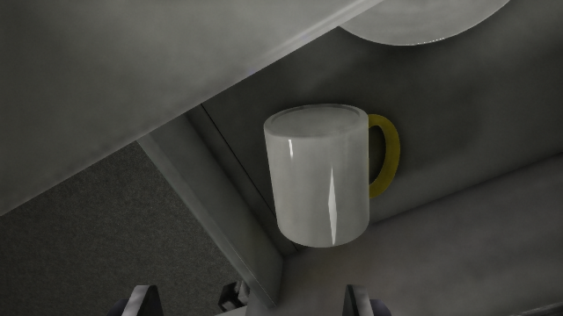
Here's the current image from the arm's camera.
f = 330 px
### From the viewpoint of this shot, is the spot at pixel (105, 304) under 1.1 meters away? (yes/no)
No

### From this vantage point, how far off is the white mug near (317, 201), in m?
0.244

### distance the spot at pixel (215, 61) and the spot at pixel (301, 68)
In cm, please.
20.2

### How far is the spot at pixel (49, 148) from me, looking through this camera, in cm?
10.7

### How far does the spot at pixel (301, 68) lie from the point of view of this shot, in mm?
283

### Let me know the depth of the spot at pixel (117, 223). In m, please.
1.268

